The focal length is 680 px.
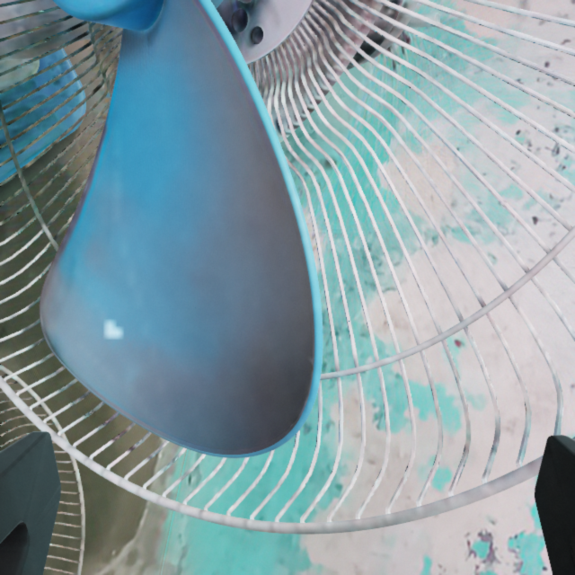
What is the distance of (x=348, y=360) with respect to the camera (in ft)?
2.338

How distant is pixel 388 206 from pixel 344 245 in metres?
0.064

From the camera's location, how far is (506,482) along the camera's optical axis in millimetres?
165

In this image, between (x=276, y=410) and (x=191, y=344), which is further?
(x=191, y=344)

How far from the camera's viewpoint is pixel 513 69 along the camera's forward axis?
0.691 meters

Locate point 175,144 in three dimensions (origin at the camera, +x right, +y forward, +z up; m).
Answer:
(-0.036, 0.221, 0.047)

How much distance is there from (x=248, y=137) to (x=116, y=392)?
12.8 centimetres

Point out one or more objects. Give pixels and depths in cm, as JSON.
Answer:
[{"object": "white back wire guard", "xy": [277, 31], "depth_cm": 24.5}, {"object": "blue fan blade", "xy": [177, 234], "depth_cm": 23.0}]

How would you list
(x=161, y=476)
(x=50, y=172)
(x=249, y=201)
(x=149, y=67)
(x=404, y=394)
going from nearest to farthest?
(x=249, y=201), (x=149, y=67), (x=50, y=172), (x=404, y=394), (x=161, y=476)

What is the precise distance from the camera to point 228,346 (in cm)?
21.4

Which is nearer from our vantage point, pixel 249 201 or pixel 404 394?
pixel 249 201

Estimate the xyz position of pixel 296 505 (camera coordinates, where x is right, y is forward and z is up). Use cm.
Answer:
(1.0, 70.5, -22.6)

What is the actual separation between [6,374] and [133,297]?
291mm

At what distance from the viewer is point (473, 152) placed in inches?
27.27

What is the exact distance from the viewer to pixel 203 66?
195 mm

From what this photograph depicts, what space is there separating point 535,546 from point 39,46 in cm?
55.4

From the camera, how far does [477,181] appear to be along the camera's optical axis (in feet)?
2.242

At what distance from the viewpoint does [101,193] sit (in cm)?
26.5
